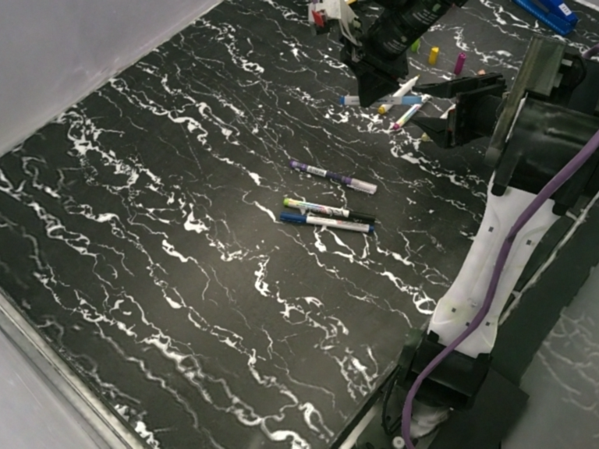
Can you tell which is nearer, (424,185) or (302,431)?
(302,431)

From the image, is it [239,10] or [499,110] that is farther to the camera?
[239,10]

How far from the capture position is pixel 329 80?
1.040 m

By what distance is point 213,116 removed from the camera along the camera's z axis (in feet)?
3.272

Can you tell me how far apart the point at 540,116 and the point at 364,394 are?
16.61 inches

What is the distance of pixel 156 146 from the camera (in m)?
0.962

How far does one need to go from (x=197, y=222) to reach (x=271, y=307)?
0.600 ft

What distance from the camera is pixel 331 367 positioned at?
758 millimetres

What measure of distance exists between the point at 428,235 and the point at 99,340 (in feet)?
1.614

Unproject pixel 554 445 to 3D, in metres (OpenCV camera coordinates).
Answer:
(0.305, 0.265, 0.705)

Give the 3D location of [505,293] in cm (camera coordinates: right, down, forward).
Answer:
(19.1, 6.4, 54.5)

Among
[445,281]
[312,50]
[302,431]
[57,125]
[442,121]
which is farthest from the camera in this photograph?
[312,50]

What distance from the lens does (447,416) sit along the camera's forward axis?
0.706m

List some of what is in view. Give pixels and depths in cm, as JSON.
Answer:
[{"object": "white pen", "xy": [327, 210], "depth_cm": 87.8}, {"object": "purple pen", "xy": [313, 169], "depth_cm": 92.0}]

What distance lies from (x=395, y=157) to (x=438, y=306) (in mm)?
385

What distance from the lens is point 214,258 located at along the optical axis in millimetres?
847

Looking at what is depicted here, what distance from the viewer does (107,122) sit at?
3.257 feet

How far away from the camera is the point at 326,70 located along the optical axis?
1.054m
